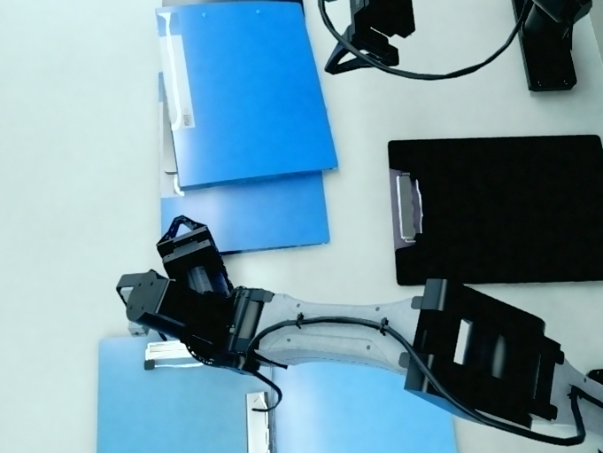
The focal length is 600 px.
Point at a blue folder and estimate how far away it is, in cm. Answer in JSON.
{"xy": [235, 87], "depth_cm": 89.6}
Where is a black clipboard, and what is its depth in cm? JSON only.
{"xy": [525, 226], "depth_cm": 84.3}
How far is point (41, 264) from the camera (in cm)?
85.6
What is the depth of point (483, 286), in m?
0.826
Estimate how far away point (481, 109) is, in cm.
91.9
